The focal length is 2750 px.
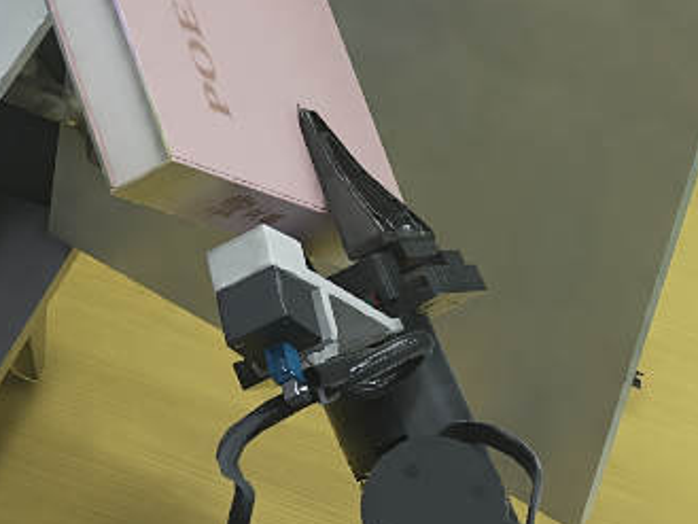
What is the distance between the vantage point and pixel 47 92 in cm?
154.7

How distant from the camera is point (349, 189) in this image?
1.158 m

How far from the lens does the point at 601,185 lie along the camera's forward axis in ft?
4.501

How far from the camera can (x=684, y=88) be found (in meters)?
1.312

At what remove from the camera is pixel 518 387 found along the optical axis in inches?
58.19

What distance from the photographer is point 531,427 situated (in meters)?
1.489

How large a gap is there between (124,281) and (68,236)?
0.186m

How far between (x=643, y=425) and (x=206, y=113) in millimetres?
744

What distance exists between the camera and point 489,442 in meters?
1.120

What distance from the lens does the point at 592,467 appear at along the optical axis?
147.9 cm

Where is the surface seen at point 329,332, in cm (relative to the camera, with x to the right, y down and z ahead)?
(-0.8, 2.8, 109.3)

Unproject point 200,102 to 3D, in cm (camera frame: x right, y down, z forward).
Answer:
(-5.9, -6.3, 109.1)

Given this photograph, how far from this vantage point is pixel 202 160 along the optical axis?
106.7 cm

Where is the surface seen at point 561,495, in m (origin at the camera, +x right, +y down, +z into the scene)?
(0.115, 0.127, 1.504)

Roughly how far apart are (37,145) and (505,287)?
32.6 cm

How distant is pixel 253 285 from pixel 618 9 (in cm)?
30.8
